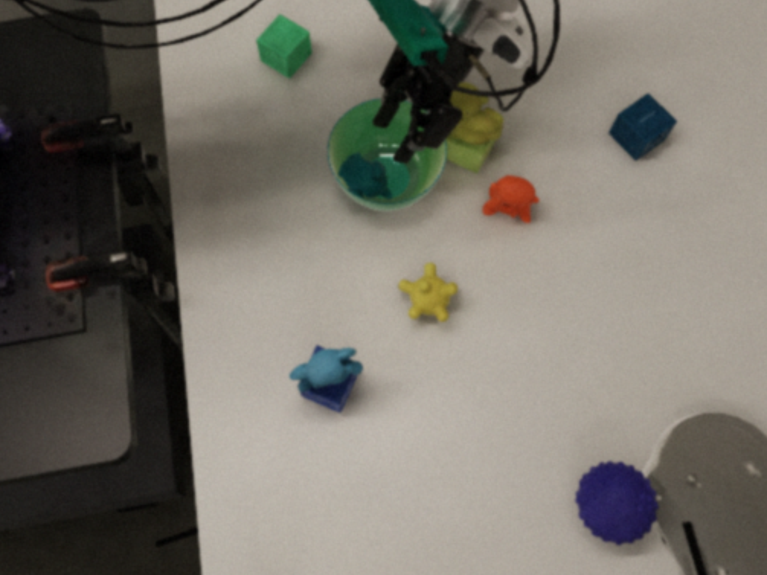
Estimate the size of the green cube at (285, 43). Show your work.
True size ≈ 7.4 cm
Endpoints: (268, 65), (300, 26)
Size in pixels = √((300 − 268)² + (65 − 26)²) = 50 px
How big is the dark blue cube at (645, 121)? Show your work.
True size ≈ 7.2 cm
Endpoints: (622, 146), (661, 106)
Size in pixels = √((661 − 622)² + (146 − 106)²) = 56 px
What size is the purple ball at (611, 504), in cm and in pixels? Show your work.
True size ≈ 8.2 cm
Endpoints: (582, 520), (650, 485)
Size in pixels = √((650 − 582)² + (520 − 485)²) = 76 px
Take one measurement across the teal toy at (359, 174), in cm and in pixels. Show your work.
True size ≈ 6.6 cm
Endpoints: (340, 166), (386, 186)
Size in pixels = √((386 − 340)² + (186 − 166)²) = 50 px
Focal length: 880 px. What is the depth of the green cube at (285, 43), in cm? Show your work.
Depth = focal length × true size / size in pixels = 880 × 7.4 / 50 = 130.2 cm
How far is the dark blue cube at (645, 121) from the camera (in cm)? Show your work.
Depth = focal length × true size / size in pixels = 880 × 7.2 / 56 = 113.1 cm
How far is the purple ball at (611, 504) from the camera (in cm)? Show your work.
Depth = focal length × true size / size in pixels = 880 × 8.2 / 76 = 94.9 cm
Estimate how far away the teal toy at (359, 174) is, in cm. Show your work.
Depth = focal length × true size / size in pixels = 880 × 6.6 / 50 = 116.2 cm
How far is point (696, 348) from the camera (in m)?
1.073
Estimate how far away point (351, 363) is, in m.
0.985
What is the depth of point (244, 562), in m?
0.993
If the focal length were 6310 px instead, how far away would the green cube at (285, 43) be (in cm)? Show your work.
Depth = focal length × true size / size in pixels = 6310 × 7.4 / 50 = 933.9 cm
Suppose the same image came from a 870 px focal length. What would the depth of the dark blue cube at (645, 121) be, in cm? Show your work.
Depth = focal length × true size / size in pixels = 870 × 7.2 / 56 = 111.9 cm
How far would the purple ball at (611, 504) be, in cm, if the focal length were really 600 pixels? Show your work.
Depth = focal length × true size / size in pixels = 600 × 8.2 / 76 = 64.7 cm
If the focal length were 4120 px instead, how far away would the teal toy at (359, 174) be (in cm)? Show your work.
Depth = focal length × true size / size in pixels = 4120 × 6.6 / 50 = 543.8 cm
